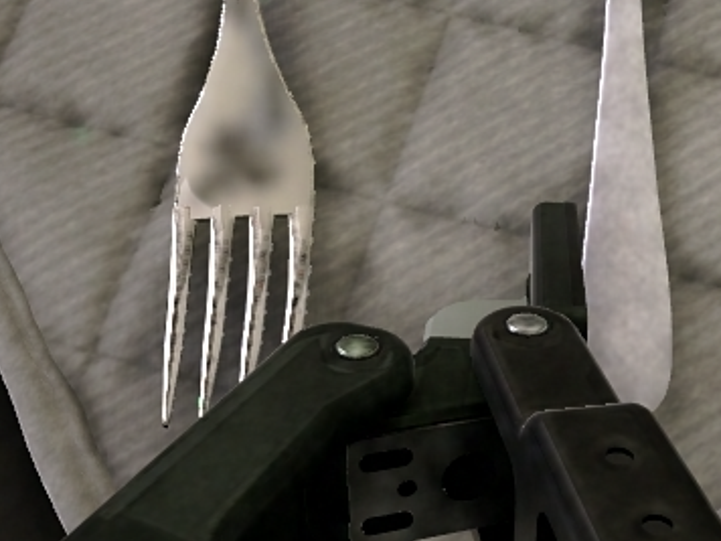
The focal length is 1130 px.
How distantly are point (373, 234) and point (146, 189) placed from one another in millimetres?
40

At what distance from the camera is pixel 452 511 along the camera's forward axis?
0.12 metres

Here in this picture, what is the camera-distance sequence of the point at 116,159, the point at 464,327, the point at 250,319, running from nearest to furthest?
1. the point at 464,327
2. the point at 250,319
3. the point at 116,159

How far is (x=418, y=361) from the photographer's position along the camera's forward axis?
129 millimetres

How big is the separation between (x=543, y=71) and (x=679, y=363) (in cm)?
5.5

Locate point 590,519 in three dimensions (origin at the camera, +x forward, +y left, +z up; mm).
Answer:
(88, -18, -19)

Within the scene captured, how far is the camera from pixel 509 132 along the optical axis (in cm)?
19.0

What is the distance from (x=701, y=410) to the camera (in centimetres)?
17.4

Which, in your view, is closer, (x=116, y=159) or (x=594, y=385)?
(x=594, y=385)

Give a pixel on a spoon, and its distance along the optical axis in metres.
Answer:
[616, 240], 0.181 metres

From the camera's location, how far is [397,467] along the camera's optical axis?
0.12m

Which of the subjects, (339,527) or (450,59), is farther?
(450,59)

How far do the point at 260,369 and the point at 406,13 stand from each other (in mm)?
101

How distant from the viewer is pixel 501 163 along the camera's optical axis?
18.9cm

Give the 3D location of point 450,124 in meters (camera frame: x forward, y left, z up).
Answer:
(0.192, -0.015, 0.025)

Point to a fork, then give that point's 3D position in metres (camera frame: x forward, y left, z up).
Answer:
(237, 120), at (0.193, 0.021, 0.025)

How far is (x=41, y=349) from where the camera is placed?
19.0 cm

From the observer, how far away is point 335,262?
189 millimetres

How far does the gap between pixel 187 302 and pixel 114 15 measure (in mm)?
58
